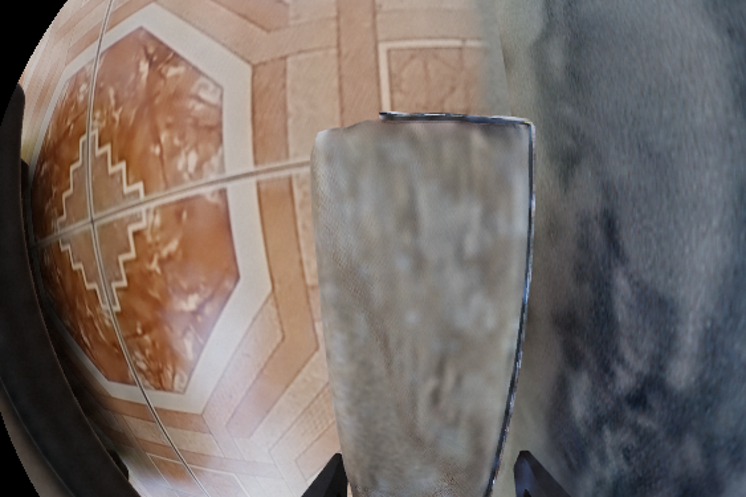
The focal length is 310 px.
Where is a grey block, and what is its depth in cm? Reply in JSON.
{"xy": [380, 235], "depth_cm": 5.8}
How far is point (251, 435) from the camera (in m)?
0.186
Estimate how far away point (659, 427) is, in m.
0.061
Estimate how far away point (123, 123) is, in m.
0.123
